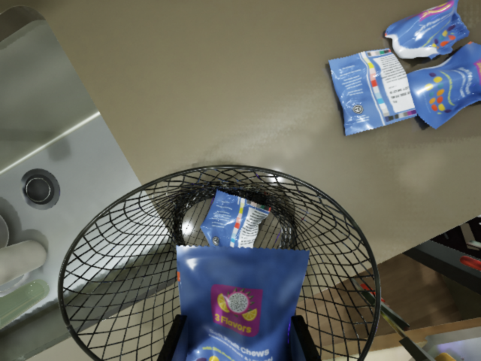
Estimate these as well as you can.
The arm brings its fingertips to the black wire mesh basket @ [83, 232] by translating the gripper 9.4 cm left, 5.3 cm up and 0.6 cm forward.
